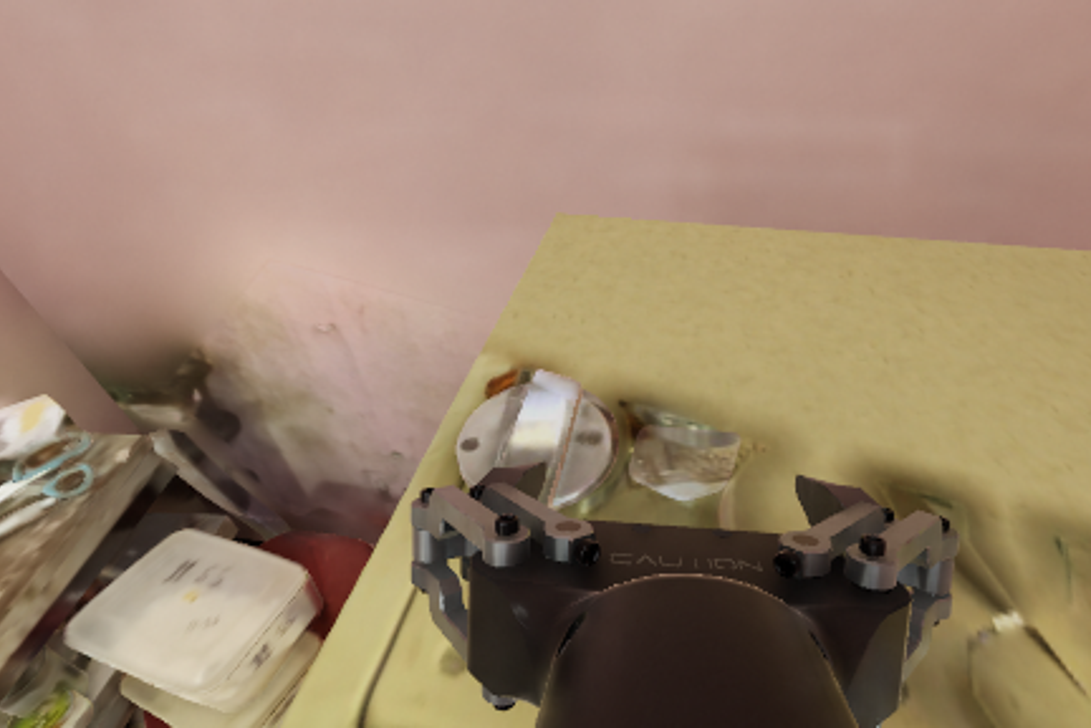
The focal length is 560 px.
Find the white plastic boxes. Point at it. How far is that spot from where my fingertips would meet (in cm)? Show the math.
Where the fingertips would meet: at (669, 468), depth: about 23.4 cm
White plastic boxes: at (195, 615), depth: about 73.9 cm
Forward = object depth - fingertip depth = 73.9 - 23.4 = 50.5 cm
Right of the fingertips: about -59.3 cm
Down from the fingertips: about 29.0 cm
Straight-line distance = sqrt(forward^2 + right^2 + down^2) = sqrt(50.5^2 + (-59.3)^2 + 29.0^2) = 83.1 cm
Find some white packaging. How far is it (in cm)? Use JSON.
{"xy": [8, 446], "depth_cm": 76.8}
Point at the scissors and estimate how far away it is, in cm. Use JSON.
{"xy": [51, 491], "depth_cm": 74.8}
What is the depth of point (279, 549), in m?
1.022
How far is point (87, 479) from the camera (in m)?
0.764
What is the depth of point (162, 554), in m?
0.807
